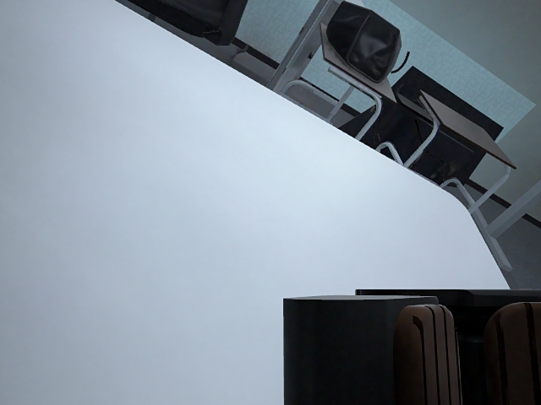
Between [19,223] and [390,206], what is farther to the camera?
[390,206]

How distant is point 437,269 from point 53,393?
1.719ft

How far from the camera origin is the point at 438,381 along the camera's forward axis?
0.162 ft

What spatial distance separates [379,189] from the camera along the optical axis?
745 millimetres

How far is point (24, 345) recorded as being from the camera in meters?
0.282

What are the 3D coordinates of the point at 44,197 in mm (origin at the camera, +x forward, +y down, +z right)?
(370, -4, -177)

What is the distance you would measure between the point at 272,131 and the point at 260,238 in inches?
9.65

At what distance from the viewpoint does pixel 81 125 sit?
45.8 centimetres

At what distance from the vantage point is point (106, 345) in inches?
12.20

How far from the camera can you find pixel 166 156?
1.635ft

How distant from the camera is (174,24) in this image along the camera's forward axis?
1.619m

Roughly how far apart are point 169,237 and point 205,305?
0.237 feet

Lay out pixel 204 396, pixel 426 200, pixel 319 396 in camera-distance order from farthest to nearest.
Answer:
pixel 426 200
pixel 204 396
pixel 319 396

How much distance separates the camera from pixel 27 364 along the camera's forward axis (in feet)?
0.902

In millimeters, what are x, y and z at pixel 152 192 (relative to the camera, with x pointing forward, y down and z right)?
(444, -9, -111)

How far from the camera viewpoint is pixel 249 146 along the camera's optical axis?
614mm

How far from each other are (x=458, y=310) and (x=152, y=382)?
0.911ft

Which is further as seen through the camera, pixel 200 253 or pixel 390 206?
pixel 390 206

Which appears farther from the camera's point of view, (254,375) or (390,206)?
(390,206)

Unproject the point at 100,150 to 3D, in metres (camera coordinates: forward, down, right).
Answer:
(0.447, -0.049, -0.161)

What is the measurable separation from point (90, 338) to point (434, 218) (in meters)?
0.617

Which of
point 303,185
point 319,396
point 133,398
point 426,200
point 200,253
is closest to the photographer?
point 319,396

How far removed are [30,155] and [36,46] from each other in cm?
18.5
